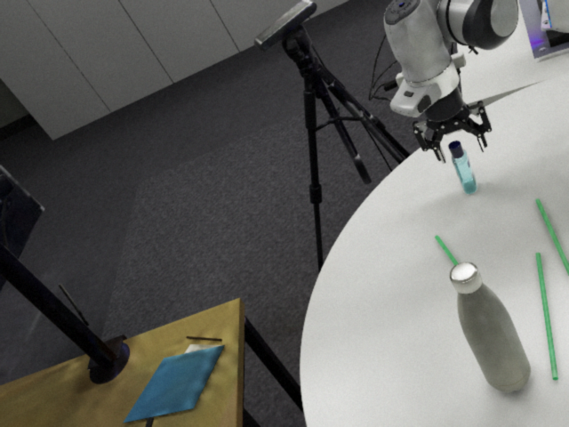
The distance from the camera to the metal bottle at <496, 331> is 0.9 m.
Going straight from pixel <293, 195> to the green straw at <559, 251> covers 1.8 m.
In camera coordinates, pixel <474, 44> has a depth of 1.1 m.
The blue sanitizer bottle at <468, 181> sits 1.3 m from the camera.
